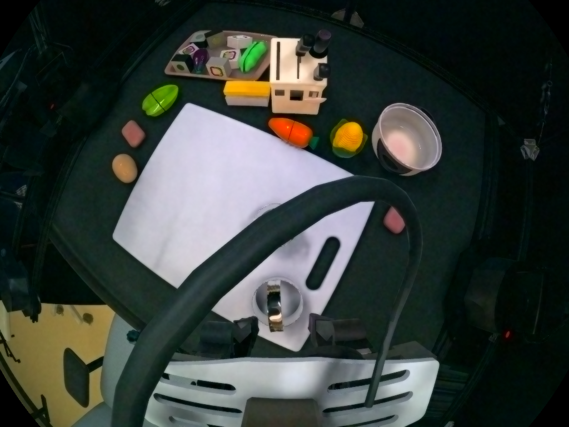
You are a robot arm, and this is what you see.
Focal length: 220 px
What is the true 3D distance from the pot at pixel (395, 144) to the spot at (111, 257)? Tell me briefly.

Close to 533 mm.

Ranking the purple toy vegetable at pixel (202, 56) and the yellow toy food at pixel (345, 136) by distance from the camera, which comes out farther? Tell me briefly.

The purple toy vegetable.

The spot at (227, 68): less than 200 mm from camera? (yes/no)

no

